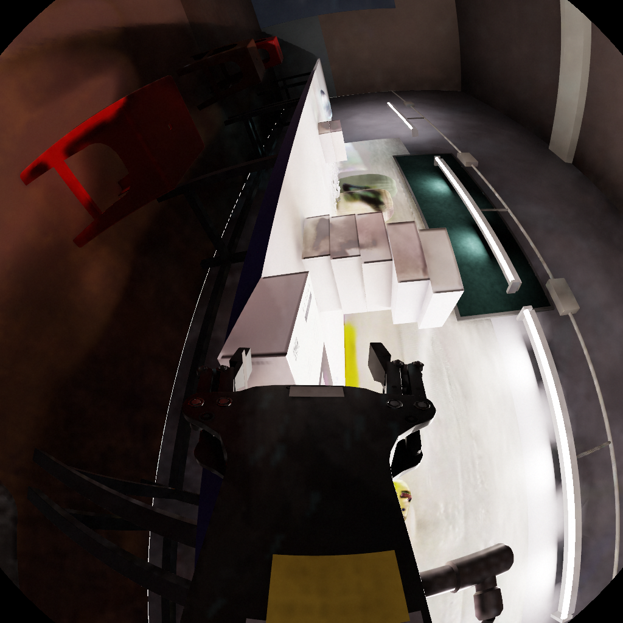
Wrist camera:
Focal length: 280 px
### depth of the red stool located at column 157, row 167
about 52.9 centimeters

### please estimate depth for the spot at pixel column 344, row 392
about 10.0 centimeters

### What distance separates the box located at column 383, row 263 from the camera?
about 42.4 centimeters

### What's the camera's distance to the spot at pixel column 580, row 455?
about 55.3 centimeters

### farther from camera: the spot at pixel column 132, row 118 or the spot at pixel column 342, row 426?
the spot at pixel column 132, row 118

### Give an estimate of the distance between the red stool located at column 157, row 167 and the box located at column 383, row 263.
about 55.9 centimeters

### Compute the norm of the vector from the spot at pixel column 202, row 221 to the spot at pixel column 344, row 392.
about 131.1 centimeters

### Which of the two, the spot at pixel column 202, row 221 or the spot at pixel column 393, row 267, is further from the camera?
the spot at pixel column 202, row 221

